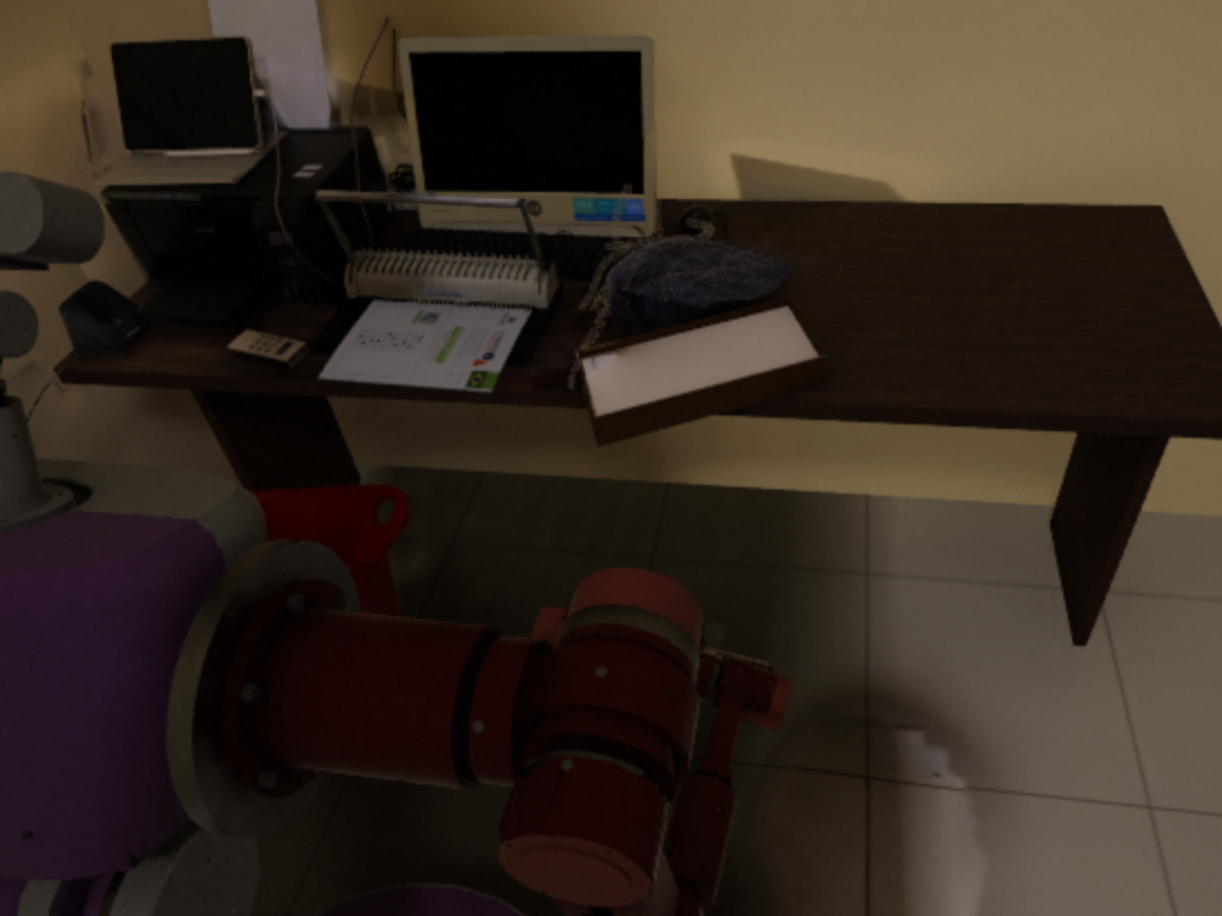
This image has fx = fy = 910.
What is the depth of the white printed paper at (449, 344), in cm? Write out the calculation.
True size ≈ 27.1 cm
Edge pixels: (346, 337), (511, 349)
Size in pixels = sqrt((511 - 346)^2 + (349 - 337)^2) = 165 px
Distance from the camera = focal length * true size / size in pixels = 910 * 27.1 / 165 = 149.5 cm
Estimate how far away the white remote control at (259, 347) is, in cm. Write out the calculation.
True size ≈ 11.8 cm
Edge pixels: (232, 343), (303, 355)
Size in pixels = sqrt((303 - 232)^2 + (355 - 343)^2) = 72 px
Distance from the camera = focal length * true size / size in pixels = 910 * 11.8 / 72 = 149.1 cm
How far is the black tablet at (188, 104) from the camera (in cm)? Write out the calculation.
True size ≈ 26.4 cm
Edge pixels: (187, 38), (190, 185)
Size in pixels = sqrt((190 - 187)^2 + (185 - 38)^2) = 147 px
Distance from the camera = focal length * true size / size in pixels = 910 * 26.4 / 147 = 163.4 cm
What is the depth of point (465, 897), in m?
1.28
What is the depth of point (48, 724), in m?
0.49
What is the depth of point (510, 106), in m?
1.59
